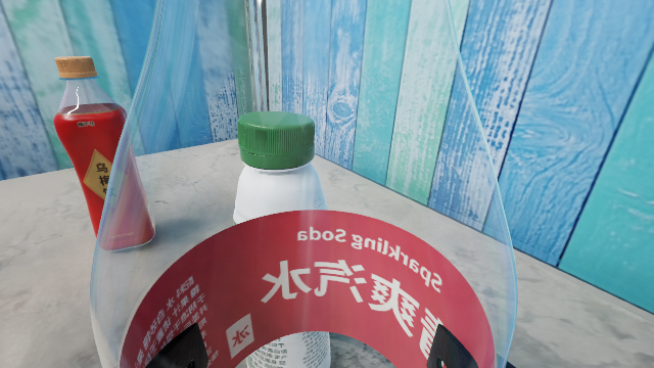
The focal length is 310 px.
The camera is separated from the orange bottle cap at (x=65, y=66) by 11.6in.
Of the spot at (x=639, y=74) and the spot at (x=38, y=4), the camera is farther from the spot at (x=38, y=4).
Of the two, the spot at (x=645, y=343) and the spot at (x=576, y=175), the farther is the spot at (x=576, y=175).
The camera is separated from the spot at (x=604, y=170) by 12.7in.
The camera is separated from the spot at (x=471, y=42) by 15.8in.
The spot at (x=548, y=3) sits 13.0in from the camera.
